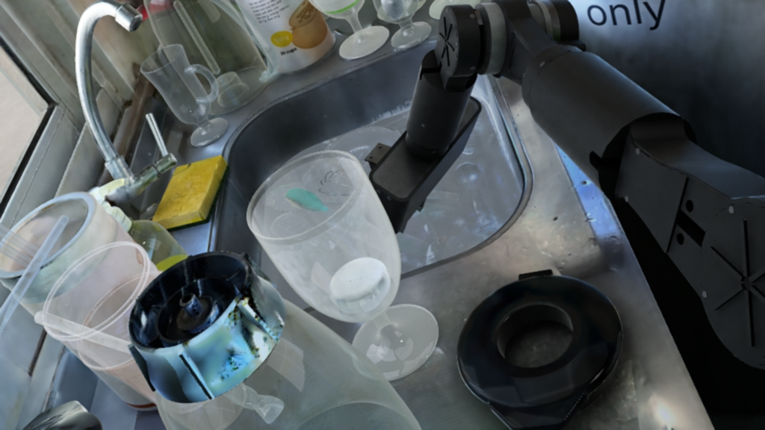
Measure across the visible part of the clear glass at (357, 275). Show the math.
True size ≈ 20.0 cm
Endpoints: (284, 165), (419, 367)
Apparent size = √((419 - 284)² + (367 - 165)²) = 243 px
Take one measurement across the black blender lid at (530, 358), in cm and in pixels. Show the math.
True size ≈ 12.2 cm
Endpoints: (486, 403), (599, 290)
Apparent size = √((599 - 486)² + (403 - 290)²) = 160 px
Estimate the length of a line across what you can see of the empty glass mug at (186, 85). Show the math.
True size ≈ 13.9 cm
Endpoints: (160, 49), (221, 135)
Apparent size = √((221 - 160)² + (135 - 49)²) = 105 px
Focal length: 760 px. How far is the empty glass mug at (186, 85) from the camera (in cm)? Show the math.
Depth = focal length × true size / apparent size = 760 × 13.9 / 105 = 100.6 cm
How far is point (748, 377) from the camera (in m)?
1.341
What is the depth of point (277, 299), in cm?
45.6
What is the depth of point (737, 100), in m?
0.957
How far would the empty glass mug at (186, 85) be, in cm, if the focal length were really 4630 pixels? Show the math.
Depth = focal length × true size / apparent size = 4630 × 13.9 / 105 = 612.9 cm
